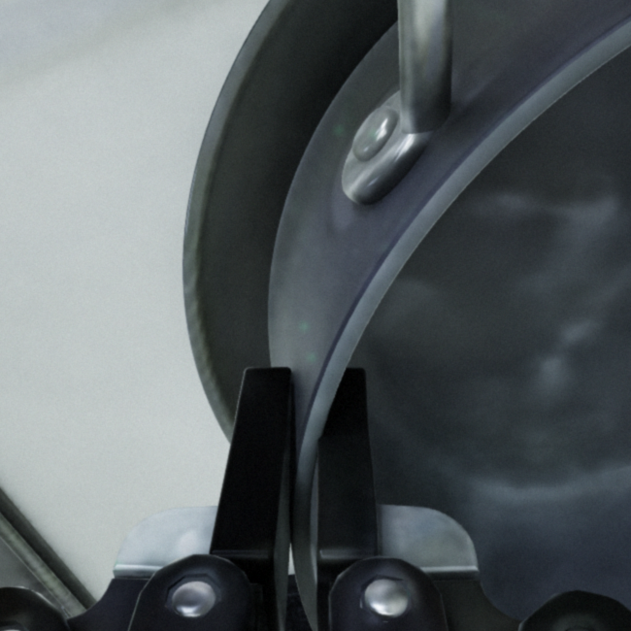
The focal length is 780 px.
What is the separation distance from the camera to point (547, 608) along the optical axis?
0.078m

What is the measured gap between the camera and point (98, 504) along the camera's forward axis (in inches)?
11.87

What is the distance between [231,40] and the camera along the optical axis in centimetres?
22.0

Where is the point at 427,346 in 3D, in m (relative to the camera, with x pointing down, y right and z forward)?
(0.008, 0.029, 0.199)

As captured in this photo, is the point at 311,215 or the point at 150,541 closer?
the point at 150,541

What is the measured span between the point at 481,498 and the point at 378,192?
141 millimetres

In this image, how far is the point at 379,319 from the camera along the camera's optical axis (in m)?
0.193

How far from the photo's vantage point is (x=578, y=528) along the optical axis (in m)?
0.218

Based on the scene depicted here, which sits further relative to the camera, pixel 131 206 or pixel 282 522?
pixel 131 206

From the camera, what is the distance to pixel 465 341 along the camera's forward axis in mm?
200

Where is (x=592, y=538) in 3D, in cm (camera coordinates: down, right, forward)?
(6.2, 7.7, 21.6)

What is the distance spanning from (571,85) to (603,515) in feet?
0.548

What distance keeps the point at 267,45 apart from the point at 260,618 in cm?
9.9

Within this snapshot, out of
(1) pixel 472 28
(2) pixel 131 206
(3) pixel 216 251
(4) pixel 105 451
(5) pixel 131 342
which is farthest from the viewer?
(4) pixel 105 451

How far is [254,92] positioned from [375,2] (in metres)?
0.035

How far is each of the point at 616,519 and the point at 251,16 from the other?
0.174m

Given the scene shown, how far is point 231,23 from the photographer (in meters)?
0.217

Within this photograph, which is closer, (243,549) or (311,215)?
(243,549)

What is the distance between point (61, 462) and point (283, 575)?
0.208m

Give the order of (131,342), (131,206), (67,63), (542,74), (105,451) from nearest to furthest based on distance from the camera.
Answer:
(542,74), (67,63), (131,206), (131,342), (105,451)

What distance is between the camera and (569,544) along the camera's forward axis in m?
0.214

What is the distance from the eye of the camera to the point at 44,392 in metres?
0.274

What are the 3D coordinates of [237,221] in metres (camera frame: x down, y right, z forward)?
(-0.021, -0.017, 0.174)
